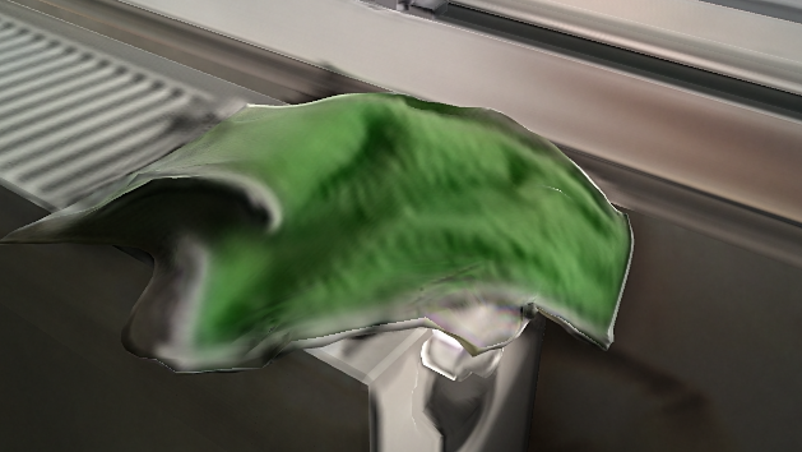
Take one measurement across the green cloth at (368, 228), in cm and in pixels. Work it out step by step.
Actual span ≈ 18.5 cm
Edges: (96, 245), (627, 213)
Span in pixels = √((627 - 96)² + (245 - 213)²) = 532 px
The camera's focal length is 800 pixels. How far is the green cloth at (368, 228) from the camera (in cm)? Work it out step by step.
Depth = focal length × actual span / span in pixels = 800 × 18.5 / 532 = 27.8 cm
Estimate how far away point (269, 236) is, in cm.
23.0
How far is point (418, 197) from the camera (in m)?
0.27
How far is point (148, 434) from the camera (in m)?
0.30
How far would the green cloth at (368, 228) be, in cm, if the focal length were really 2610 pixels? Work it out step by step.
Depth = focal length × actual span / span in pixels = 2610 × 18.5 / 532 = 90.8 cm
